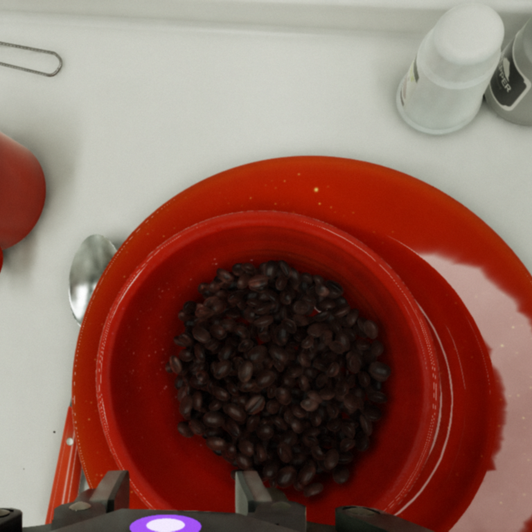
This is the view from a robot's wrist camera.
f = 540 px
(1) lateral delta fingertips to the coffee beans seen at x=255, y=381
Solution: Right: 38 mm.
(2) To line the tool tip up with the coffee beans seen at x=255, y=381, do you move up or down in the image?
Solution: Up.
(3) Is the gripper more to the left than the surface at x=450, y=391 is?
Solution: Yes.
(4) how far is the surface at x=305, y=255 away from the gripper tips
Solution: 147 mm.
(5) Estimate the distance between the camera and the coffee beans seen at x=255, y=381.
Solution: 287 mm.
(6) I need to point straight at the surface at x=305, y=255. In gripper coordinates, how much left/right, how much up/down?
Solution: Right: 63 mm, up: 96 mm.
